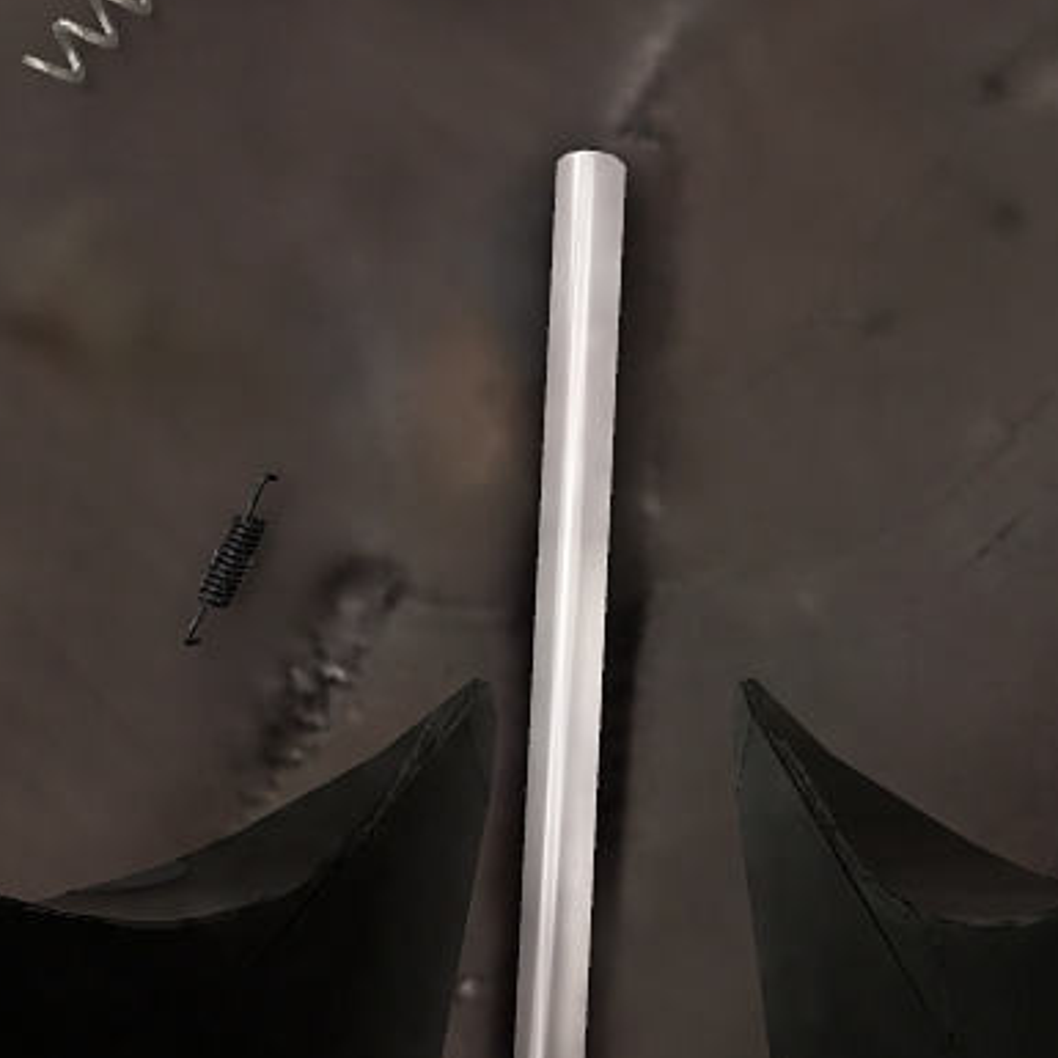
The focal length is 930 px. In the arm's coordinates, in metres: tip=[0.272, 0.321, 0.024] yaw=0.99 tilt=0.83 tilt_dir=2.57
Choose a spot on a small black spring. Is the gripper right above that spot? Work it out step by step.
Small black spring: pixel (215, 583)
Spot straight below the gripper: (626, 634)
Gap right in the picture ≈ -0.089 m
Gap up in the picture ≈ 0.010 m
Picture right, in the arm's axes = (cos(yaw), sin(yaw)) = (cos(0.99), sin(0.99)) = (0.549, 0.836)
Picture up, in the arm's axes = (-sin(yaw), cos(yaw)) = (-0.836, 0.549)
Move = gap right × picture right + gap up × picture up = -0.089 × (0.549, 0.836) + 0.010 × (-0.836, 0.549) = (-0.057, -0.069) m
Goal = tip + move = (0.272, 0.321) + (-0.057, -0.069) = (0.215, 0.252) m
Length of the move = √((-0.057)² + (-0.069)²) = 0.089 m
Lined up (within 0.02 m)? 0.089 ≥ 0.02, so no
